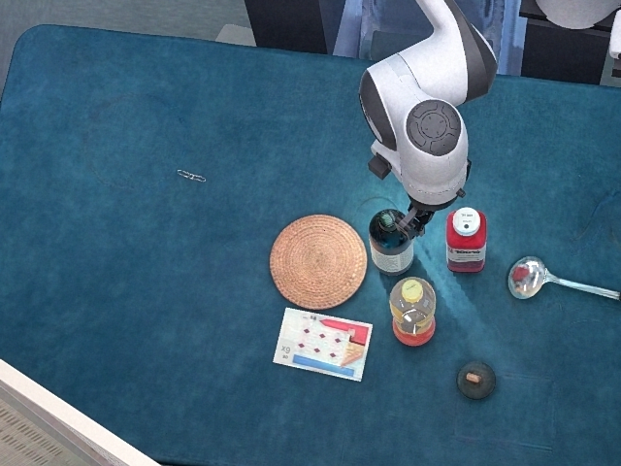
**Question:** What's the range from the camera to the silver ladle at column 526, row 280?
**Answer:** It's 2.43m away.

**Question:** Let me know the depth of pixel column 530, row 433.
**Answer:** 2.39m from the camera.

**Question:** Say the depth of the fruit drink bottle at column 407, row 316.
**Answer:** The camera is 2.28m from the fruit drink bottle at column 407, row 316.

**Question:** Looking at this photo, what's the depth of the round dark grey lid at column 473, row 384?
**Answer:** It's roughly 2.41m from the lens.

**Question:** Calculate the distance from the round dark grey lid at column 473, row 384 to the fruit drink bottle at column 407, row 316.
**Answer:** About 0.20m.

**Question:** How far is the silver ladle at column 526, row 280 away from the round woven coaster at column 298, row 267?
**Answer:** It comes to 0.36m.

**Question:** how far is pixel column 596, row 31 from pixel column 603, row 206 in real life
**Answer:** 0.31m

